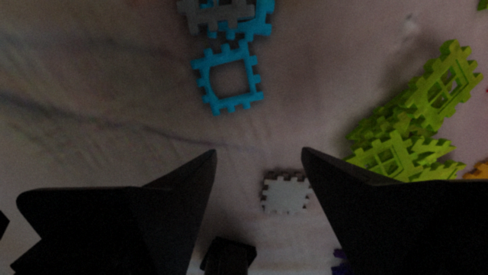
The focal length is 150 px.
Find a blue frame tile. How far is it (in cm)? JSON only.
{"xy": [236, 54], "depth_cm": 12.4}
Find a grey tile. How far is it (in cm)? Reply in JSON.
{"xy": [248, 12], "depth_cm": 10.9}
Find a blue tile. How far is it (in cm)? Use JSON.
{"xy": [252, 30], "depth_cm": 11.8}
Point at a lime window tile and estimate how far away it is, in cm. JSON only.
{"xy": [433, 73], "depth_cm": 10.9}
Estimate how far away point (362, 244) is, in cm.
6.1
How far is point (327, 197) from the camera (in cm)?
8.1
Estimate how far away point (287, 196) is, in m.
0.171
